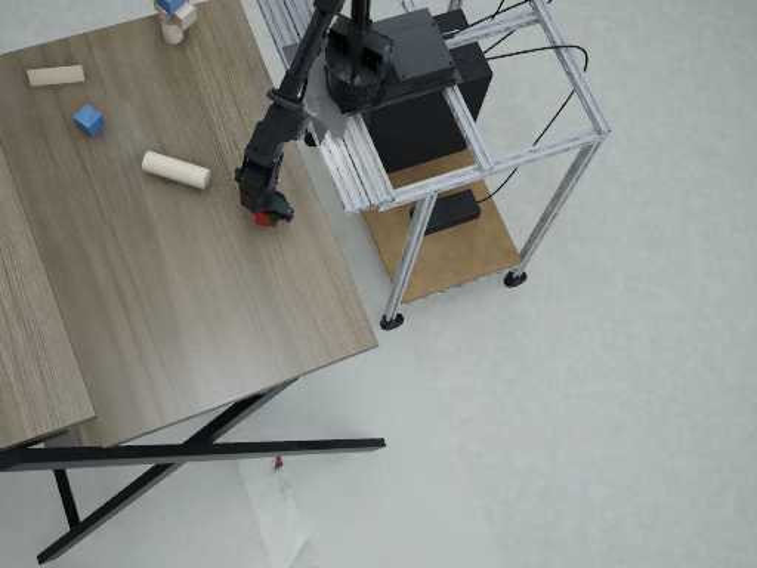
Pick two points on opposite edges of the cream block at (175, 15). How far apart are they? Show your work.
Physical size ≈ 5.5 cm
Edges: (159, 15), (196, 15)
Apparent size = 196 - 159 = 37 px
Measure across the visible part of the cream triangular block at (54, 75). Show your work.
Physical size ≈ 8.2 cm
Edges: (28, 78), (83, 73)
Apparent size = sqrt((83 - 28)^2 + (78 - 73)^2) = 55 px
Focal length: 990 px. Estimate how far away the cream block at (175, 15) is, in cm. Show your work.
Distance from the camera = focal length * physical size / apparent size = 990 * 5.5 / 37 = 147.2 cm
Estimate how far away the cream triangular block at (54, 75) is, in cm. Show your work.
Distance from the camera = focal length * physical size / apparent size = 990 * 8.2 / 55 = 147.6 cm
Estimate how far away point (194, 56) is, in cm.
155.4
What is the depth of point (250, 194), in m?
1.31
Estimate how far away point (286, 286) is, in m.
1.43
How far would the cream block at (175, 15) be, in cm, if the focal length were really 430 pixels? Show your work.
Distance from the camera = focal length * physical size / apparent size = 430 * 5.5 / 37 = 63.9 cm
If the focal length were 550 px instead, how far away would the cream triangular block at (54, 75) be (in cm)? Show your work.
Distance from the camera = focal length * physical size / apparent size = 550 * 8.2 / 55 = 82.0 cm
